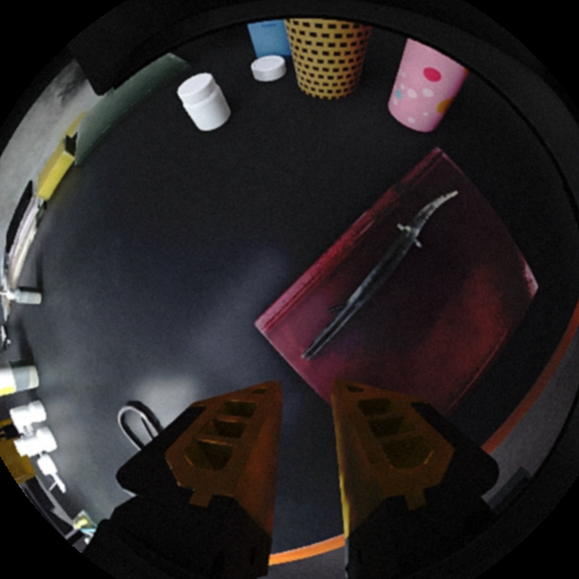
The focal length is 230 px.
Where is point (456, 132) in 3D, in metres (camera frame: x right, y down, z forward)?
(0.156, -0.149, 0.143)

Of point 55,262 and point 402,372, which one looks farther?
point 55,262

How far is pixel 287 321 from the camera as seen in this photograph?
138mm

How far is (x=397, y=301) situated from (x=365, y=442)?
0.344 ft

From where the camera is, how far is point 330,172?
0.15 meters

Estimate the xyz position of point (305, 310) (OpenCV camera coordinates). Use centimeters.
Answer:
(1.0, 1.3, 13.7)

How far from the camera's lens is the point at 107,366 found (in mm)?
163

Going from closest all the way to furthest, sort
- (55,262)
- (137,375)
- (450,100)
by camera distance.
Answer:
(450,100) < (137,375) < (55,262)

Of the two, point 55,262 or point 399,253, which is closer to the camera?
point 399,253

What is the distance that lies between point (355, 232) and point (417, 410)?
0.11m

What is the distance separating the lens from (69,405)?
170mm

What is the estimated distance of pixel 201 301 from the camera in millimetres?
156

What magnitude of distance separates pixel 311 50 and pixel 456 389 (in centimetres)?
26.2

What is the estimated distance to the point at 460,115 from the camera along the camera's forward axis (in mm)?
143

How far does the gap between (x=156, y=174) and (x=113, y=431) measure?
0.26 m

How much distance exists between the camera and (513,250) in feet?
0.40

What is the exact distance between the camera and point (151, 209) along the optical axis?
0.551 ft
